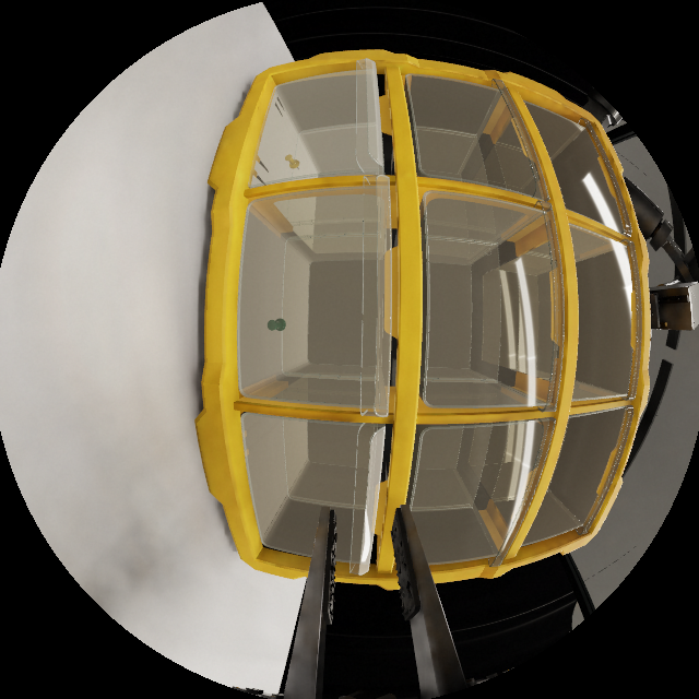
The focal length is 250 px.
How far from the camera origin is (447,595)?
812 mm

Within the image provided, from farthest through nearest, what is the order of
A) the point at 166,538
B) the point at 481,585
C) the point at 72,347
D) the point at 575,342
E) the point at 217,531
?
1. the point at 481,585
2. the point at 217,531
3. the point at 575,342
4. the point at 166,538
5. the point at 72,347

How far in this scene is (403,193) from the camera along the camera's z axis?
0.330ft

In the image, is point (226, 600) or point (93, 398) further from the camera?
point (226, 600)

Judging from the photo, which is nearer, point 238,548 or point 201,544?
point 201,544

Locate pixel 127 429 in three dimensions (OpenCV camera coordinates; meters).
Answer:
(-0.092, 0.033, 0.069)

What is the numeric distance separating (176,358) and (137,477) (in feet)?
0.20

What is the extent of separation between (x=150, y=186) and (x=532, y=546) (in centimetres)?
32.8

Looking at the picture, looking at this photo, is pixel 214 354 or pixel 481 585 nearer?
pixel 214 354

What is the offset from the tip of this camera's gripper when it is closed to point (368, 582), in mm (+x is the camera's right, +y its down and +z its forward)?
(5, 72, 13)

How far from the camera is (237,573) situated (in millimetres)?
126

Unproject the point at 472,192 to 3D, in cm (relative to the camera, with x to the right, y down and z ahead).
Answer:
(6.6, -8.4, 10.2)

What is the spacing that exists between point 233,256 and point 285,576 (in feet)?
0.70

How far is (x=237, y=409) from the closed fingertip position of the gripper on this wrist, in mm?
88

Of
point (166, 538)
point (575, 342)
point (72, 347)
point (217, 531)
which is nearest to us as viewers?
point (72, 347)

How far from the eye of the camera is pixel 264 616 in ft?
0.47

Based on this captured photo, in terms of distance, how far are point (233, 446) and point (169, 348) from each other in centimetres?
6.2

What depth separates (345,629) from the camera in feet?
2.17

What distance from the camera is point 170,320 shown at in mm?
99

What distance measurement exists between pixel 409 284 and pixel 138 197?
0.13 meters

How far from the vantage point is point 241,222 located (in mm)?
116

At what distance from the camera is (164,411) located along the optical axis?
0.09 m

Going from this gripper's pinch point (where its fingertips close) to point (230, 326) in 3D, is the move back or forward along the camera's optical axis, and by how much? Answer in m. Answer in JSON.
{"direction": "forward", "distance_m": 0.019}

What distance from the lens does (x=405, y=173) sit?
9.9cm

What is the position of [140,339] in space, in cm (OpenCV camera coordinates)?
(-9.0, -0.4, 7.9)

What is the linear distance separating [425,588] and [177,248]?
0.18 m

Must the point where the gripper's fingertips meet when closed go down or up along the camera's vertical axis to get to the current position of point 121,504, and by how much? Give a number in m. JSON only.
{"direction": "up", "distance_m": 0.020}
